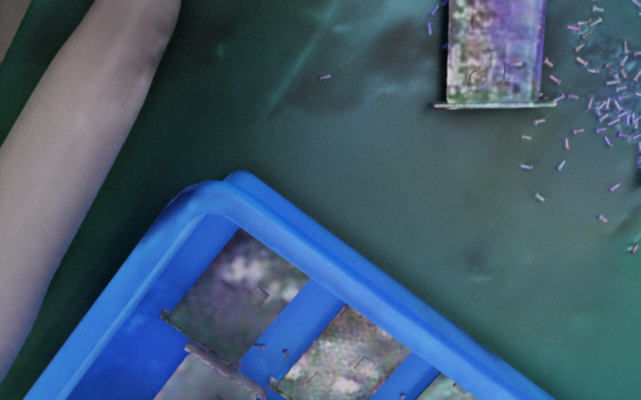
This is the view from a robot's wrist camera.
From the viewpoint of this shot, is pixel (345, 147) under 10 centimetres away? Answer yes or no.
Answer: No
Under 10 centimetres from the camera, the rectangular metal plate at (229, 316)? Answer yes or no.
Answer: No
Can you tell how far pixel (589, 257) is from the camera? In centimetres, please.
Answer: About 24.4 centimetres
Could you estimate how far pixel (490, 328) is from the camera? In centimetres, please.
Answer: About 25.3 centimetres
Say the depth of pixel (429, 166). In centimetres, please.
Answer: About 23.4 centimetres
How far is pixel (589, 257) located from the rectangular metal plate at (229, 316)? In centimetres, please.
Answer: About 14.9 centimetres
